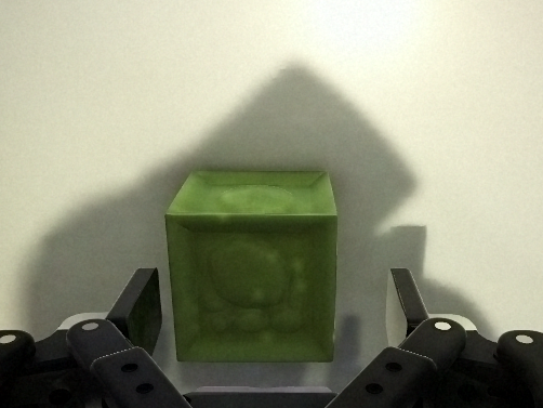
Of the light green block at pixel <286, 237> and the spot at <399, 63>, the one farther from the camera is the spot at <399, 63>.
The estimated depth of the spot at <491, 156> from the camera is 9.1 in.
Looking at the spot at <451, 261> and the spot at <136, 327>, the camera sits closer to the spot at <136, 327>.
